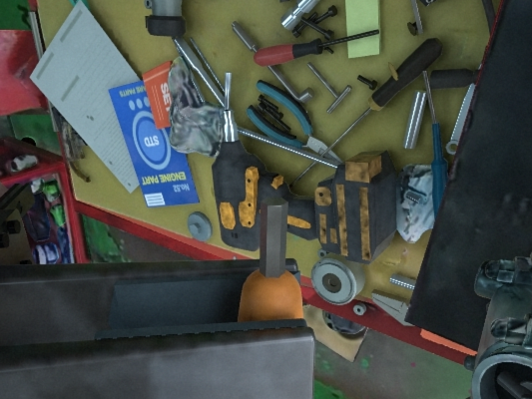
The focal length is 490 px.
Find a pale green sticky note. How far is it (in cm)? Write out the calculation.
Pixel: (362, 3)
Opposite edges: (346, 22), (380, 20)
Apparent size = √((380 - 346)² + (22 - 20)²) = 34 px
True size ≈ 3.9 cm
Depth = focal length · true size / apparent size = 490 · 3.9 / 34 = 56.2 cm
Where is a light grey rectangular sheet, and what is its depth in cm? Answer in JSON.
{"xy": [88, 81], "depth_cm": 84.4}
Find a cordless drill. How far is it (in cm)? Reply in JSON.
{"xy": [355, 226], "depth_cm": 58.8}
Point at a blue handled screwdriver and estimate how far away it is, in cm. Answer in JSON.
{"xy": [438, 186], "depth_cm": 56.3}
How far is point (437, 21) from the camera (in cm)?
51.3
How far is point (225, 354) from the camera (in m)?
0.093
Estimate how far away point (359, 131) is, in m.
0.614
